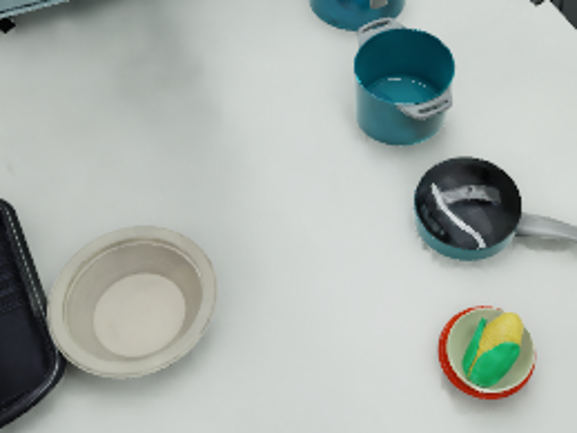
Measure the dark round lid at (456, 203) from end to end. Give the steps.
Actual span: about 11.1 cm
Opposite edges: (414, 203), (520, 203)
Span in the image = 520 - 414 = 106 px
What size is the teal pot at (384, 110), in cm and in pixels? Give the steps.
Actual span: about 13.4 cm
Opposite edges: (404, 27), (404, 144)
Span in the image = 144 - 27 = 117 px
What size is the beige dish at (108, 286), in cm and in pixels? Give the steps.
Actual span: about 15.8 cm
Opposite edges: (49, 301), (216, 301)
Span in the image = 216 - 49 = 167 px
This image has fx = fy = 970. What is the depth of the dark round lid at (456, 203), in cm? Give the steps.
Distance = focal length * actual span / span in the image = 970 * 11.1 / 106 = 101.6 cm
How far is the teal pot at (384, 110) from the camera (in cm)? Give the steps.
Distance = focal length * actual span / span in the image = 970 * 13.4 / 117 = 111.1 cm
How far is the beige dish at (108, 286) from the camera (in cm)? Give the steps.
Distance = focal length * actual span / span in the image = 970 * 15.8 / 167 = 91.8 cm
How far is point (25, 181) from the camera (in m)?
1.049
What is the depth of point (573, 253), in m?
1.015
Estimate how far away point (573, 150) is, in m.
1.101
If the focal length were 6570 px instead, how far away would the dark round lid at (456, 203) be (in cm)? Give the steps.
Distance = focal length * actual span / span in the image = 6570 * 11.1 / 106 = 688.0 cm
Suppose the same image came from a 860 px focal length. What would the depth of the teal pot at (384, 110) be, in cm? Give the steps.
Distance = focal length * actual span / span in the image = 860 * 13.4 / 117 = 98.5 cm
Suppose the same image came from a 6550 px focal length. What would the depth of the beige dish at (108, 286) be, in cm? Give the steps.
Distance = focal length * actual span / span in the image = 6550 * 15.8 / 167 = 619.7 cm
